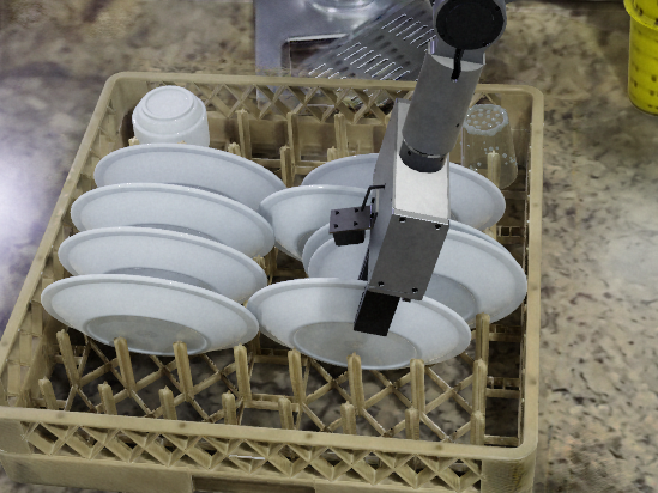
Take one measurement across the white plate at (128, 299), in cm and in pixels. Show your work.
Physical span ≈ 20.3 cm
Opposite edges: (40, 300), (258, 331)
Span in pixels = √((258 - 40)² + (331 - 300)²) = 220 px
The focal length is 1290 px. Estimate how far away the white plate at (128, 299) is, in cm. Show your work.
Distance from the camera = focal length × physical span / span in pixels = 1290 × 20.3 / 220 = 119.0 cm
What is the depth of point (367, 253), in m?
1.091
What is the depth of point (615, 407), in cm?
122.1
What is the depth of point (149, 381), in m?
1.270
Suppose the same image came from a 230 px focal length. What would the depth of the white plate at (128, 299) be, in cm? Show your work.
Distance from the camera = focal length × physical span / span in pixels = 230 × 20.3 / 220 = 21.2 cm
